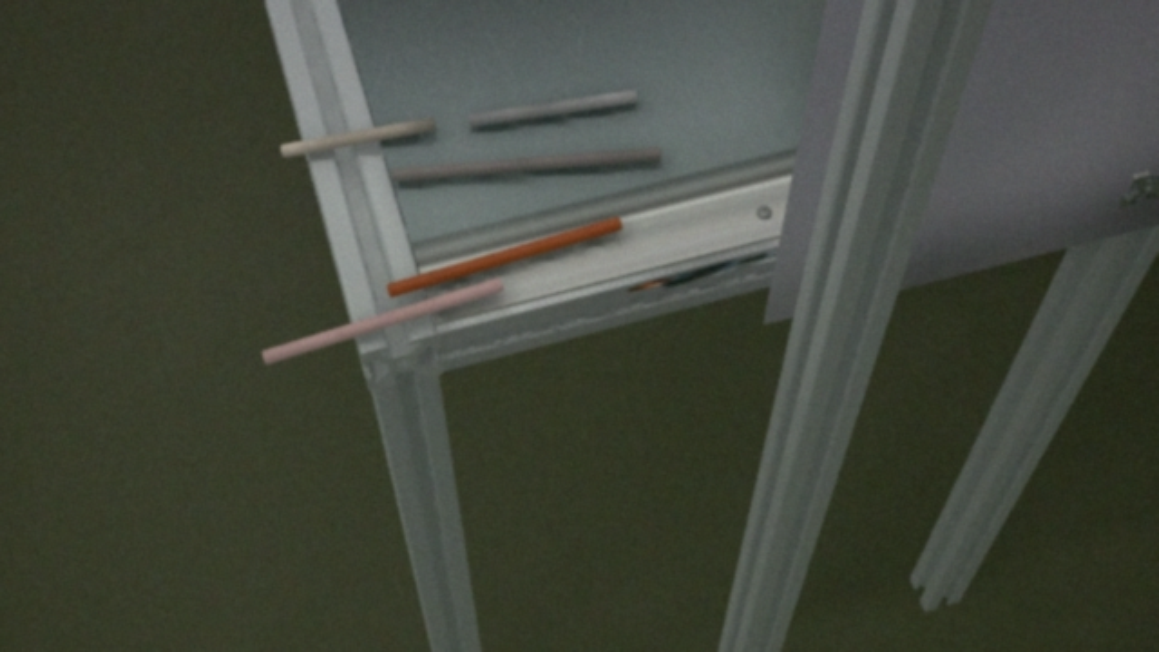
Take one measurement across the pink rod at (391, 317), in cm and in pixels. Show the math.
True size ≈ 13.9 cm
Edges: (262, 358), (501, 284)
Size in pixels = √((501 - 262)² + (358 - 284)²) = 250 px
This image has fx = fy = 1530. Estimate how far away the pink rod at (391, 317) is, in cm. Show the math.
Distance = focal length · true size / size in pixels = 1530 · 13.9 / 250 = 85.1 cm
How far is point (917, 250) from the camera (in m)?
0.931
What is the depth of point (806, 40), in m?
0.981
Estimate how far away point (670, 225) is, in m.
0.905
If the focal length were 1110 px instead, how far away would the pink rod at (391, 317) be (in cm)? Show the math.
Distance = focal length · true size / size in pixels = 1110 · 13.9 / 250 = 61.7 cm
